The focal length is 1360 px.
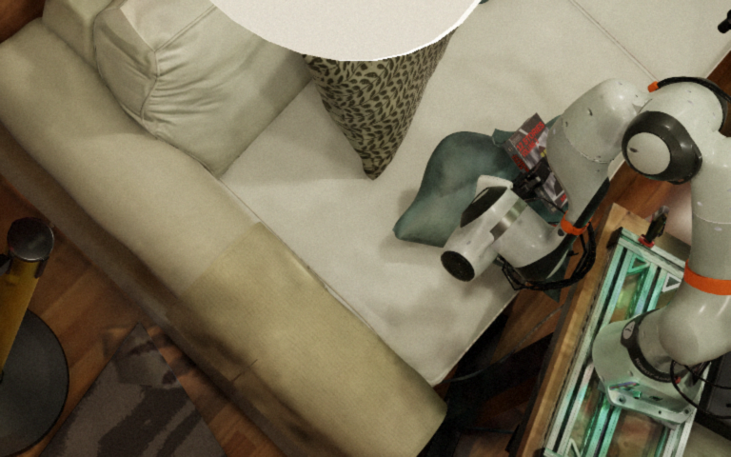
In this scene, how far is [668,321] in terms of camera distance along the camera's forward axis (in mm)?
2130

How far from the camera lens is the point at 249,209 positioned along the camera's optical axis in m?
2.69

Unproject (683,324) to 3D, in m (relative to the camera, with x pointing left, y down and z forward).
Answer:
(-0.493, 0.148, 2.110)

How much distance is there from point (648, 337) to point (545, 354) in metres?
0.32

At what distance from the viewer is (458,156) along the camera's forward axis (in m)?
2.66

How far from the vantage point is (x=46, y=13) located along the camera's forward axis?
7.955 feet

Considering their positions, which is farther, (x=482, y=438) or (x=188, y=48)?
(x=482, y=438)

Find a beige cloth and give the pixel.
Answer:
(286, 320)

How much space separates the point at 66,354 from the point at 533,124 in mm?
1125

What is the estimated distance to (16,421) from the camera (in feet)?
9.32

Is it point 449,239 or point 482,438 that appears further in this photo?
point 482,438

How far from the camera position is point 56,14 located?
2.40 metres

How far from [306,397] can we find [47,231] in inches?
26.12

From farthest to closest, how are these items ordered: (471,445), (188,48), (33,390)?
(471,445), (33,390), (188,48)

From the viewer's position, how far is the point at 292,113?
109.50 inches

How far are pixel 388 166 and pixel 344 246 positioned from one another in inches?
8.01

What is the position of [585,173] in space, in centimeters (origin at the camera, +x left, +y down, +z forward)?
(-35.2, -8.7, 217.3)

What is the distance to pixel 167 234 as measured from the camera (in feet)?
7.94
